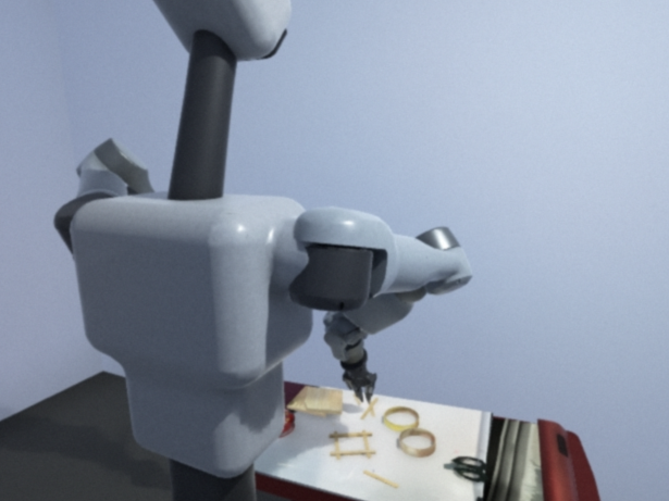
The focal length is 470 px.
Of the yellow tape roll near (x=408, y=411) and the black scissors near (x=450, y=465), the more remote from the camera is the yellow tape roll.
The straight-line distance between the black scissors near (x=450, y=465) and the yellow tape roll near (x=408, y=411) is twenty-three centimetres.
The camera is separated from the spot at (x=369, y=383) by one hundred twenty-three centimetres.
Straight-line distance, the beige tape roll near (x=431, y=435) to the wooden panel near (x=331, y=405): twenty-nine centimetres.
